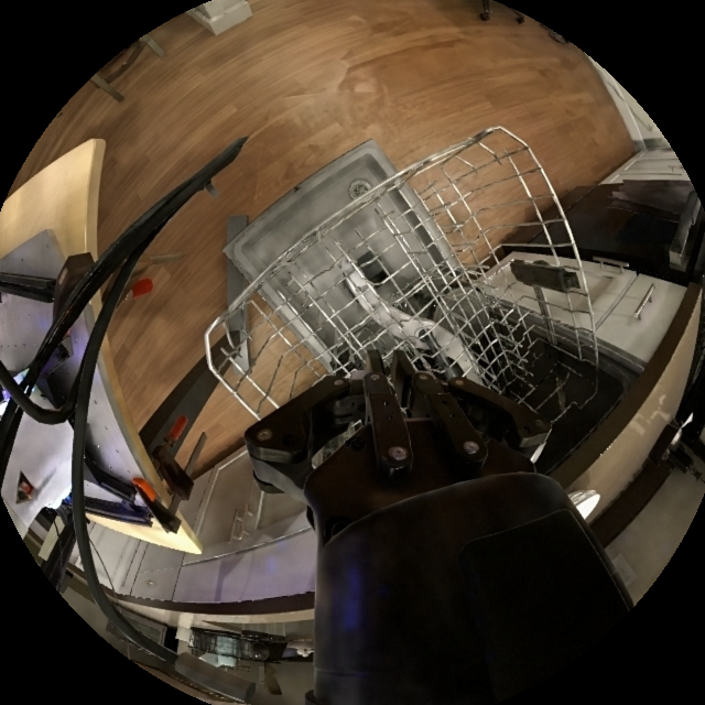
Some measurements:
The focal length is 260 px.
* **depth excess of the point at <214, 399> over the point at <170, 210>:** 42.0 inches
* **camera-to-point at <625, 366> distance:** 12.2 inches
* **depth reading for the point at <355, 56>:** 23.8 inches
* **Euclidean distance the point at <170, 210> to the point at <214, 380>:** 27.8 inches
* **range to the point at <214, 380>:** 26.4 inches
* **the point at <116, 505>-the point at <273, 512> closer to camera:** The point at <116, 505>
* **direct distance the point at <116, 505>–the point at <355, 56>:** 64.8 inches
